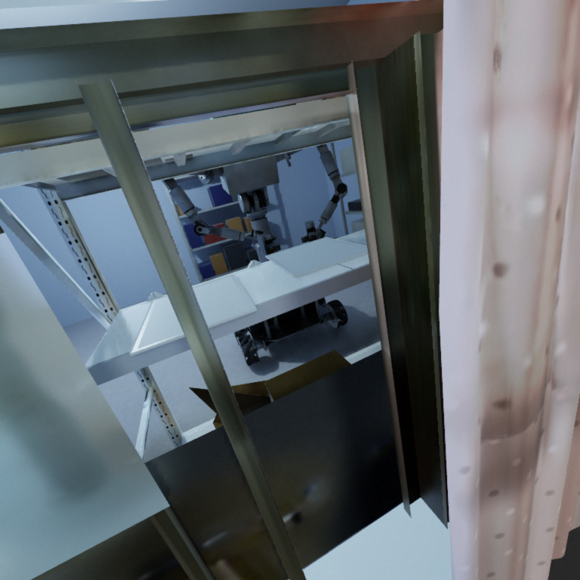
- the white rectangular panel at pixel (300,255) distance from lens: 41.7 inches.
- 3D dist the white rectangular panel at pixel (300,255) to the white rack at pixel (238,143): 17.1 inches.
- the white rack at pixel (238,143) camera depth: 32.2 inches.
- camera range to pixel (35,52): 12.8 inches.
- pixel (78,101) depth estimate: 12.9 inches.
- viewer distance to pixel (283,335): 65.0 inches.
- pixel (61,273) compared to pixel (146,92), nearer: Pixel (146,92).
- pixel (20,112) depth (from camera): 12.5 inches.
